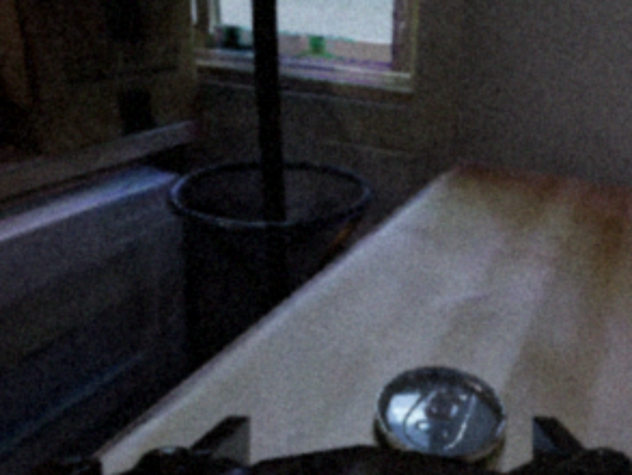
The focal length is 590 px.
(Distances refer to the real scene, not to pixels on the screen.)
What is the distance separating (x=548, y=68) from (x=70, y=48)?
0.776 meters

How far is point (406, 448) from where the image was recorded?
210 mm

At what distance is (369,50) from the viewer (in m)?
1.119

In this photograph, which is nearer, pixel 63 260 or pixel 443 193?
pixel 443 193

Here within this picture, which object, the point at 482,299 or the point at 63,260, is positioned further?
the point at 63,260

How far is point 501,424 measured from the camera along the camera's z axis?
221 mm

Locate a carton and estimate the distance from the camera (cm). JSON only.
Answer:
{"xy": [124, 63], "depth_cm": 109.9}

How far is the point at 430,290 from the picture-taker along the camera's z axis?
589mm

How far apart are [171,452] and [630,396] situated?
409mm

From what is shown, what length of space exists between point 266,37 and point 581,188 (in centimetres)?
53.1

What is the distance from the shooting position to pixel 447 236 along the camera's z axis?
2.326ft

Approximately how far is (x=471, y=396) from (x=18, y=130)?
998mm

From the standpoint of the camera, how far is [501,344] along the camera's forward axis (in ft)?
1.642

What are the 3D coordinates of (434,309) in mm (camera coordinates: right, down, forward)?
(117, 69, 555)

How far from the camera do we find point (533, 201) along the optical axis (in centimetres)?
81.6

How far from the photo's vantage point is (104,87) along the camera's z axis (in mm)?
1078

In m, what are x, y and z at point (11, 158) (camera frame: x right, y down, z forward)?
(-0.471, -0.129, 1.015)

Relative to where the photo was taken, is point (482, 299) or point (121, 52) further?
point (121, 52)
